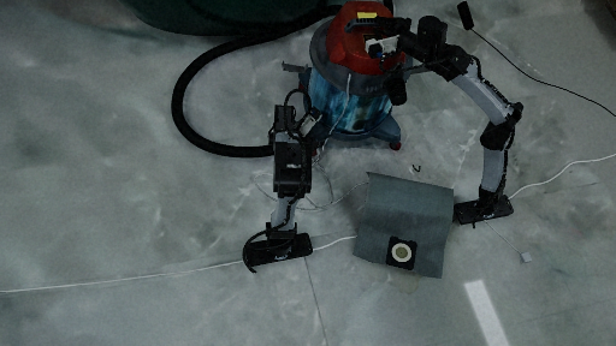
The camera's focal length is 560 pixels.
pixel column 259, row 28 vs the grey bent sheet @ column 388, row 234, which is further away pixel column 259, row 28
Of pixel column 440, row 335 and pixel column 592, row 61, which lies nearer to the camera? pixel column 440, row 335
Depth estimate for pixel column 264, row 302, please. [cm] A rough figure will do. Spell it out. one hundred sixty-three centimetres
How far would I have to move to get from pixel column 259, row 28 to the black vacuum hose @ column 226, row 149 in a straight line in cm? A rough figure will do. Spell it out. fifty-three centimetres
